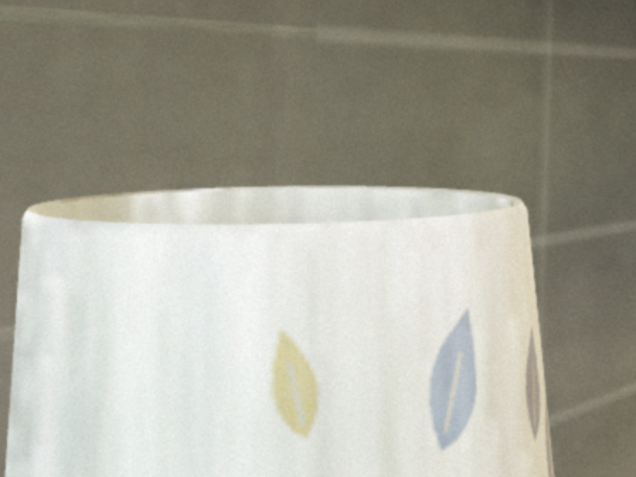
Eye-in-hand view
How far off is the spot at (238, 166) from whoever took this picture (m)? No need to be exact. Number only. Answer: 0.54
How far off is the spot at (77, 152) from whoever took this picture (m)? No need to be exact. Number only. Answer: 0.47
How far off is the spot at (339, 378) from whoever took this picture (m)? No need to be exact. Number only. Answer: 0.13
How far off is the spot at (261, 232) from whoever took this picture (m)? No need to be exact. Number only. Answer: 0.13
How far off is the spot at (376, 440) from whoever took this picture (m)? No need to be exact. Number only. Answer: 0.13
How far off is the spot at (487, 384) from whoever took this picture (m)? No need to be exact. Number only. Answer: 0.14
